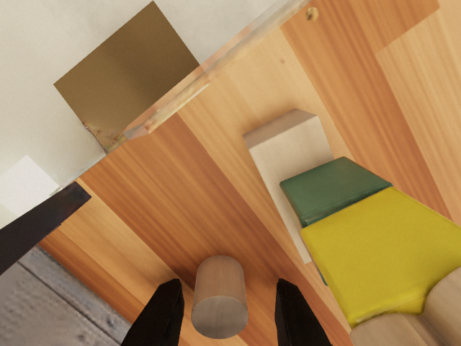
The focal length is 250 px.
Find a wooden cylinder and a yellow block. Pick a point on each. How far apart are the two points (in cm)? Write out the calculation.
Wooden cylinder: pixel (228, 297), depth ≈ 11.7 cm
Yellow block: pixel (377, 255), depth ≈ 5.2 cm
Difference in the image plane ≈ 5.2 cm
Depth difference = 11.7 − 5.2 = 6.5 cm
Straight-line distance = √(difference in the image plane² + depth difference²) = √(5.2² + 6.5²) = 8.3 cm
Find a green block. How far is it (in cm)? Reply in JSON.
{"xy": [313, 200], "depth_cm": 7.7}
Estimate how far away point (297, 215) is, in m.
0.076
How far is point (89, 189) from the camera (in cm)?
12.9
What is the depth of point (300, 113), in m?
0.105
